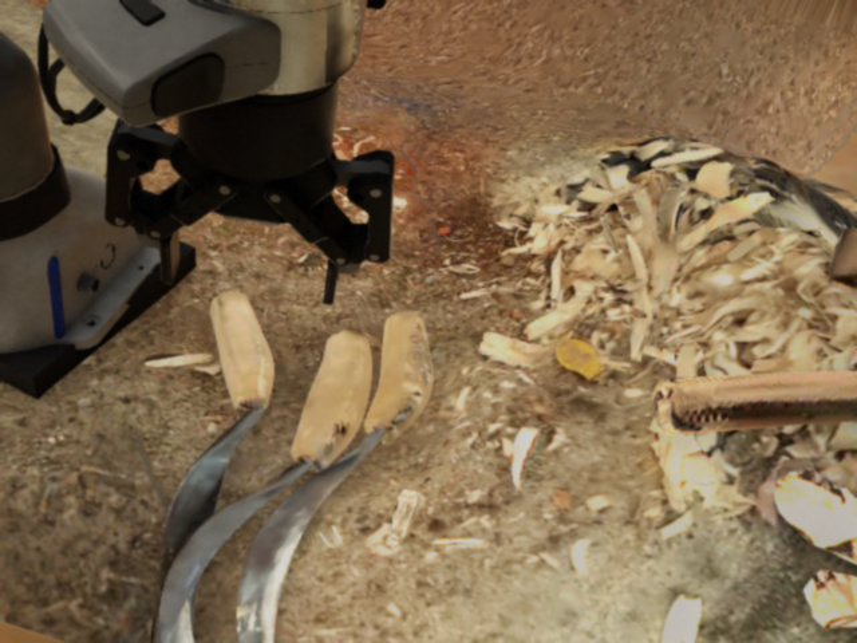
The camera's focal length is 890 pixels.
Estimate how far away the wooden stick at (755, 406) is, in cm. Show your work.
Actual size ≈ 3.9 cm
Opposite edges: (753, 373), (757, 428)
Size in the image = sqrt((757 - 753)^2 + (428 - 373)^2) = 55 px
Distance = focal length * actual size / size in the image = 890 * 3.9 / 55 = 63.1 cm
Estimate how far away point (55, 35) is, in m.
0.346
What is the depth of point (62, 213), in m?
0.696
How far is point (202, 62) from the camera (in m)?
0.339
